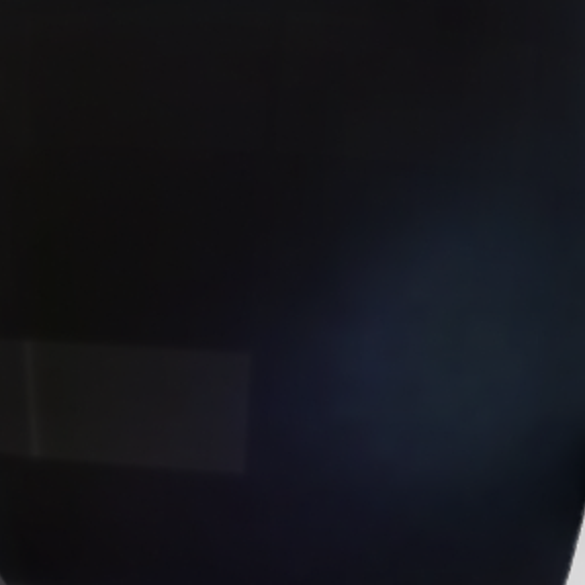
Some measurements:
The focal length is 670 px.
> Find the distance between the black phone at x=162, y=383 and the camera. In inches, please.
About 2.7in.
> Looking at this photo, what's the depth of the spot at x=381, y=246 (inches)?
About 2.6in.
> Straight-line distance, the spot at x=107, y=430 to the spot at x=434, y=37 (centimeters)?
About 5.2cm.
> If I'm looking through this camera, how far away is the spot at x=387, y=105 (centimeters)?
About 6.3cm.
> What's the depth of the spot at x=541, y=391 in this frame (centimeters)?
About 6.9cm.
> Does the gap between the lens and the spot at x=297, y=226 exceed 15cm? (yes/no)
No.
